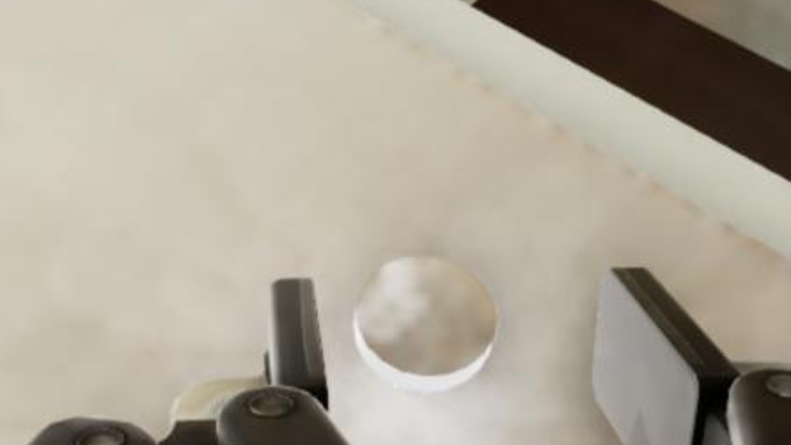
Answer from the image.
In gripper coordinates, the offset from the fingertips to pixel [355, 206] is 0.5 inches to the left, 0.2 inches up and 1.6 inches forward.
In gripper coordinates, the offset from the fingertips to pixel [456, 52] is 0.5 inches to the right, 1.0 inches up and 3.4 inches forward.
